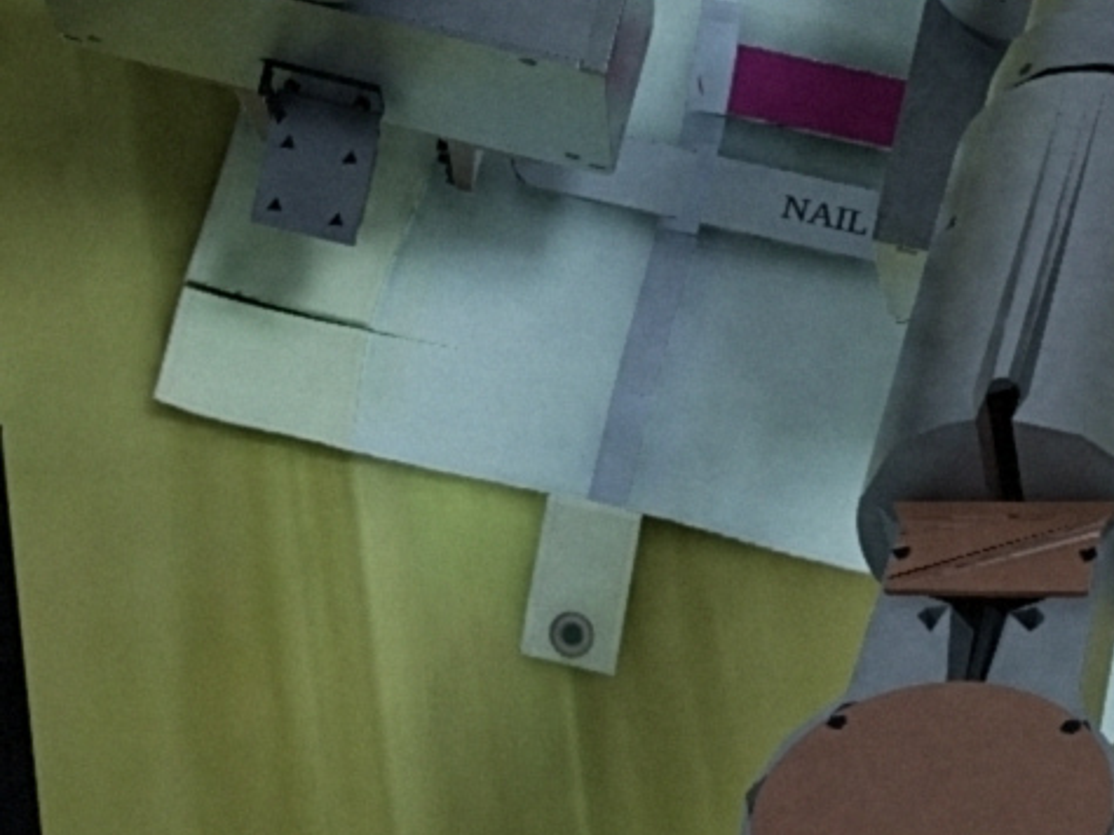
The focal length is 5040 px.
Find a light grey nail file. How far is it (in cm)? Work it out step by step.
Pixel: (768, 193)
Edges: (787, 246), (803, 174)
Span in pixels = sqrt((803 - 787)**2 + (246 - 174)**2) = 74 px
Physical span ~ 2.0 cm
Depth = focal length * physical span / span in pixels = 5040 * 2.0 / 74 = 136.2 cm
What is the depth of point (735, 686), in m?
1.33
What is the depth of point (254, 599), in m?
1.33
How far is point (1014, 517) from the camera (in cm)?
88.0
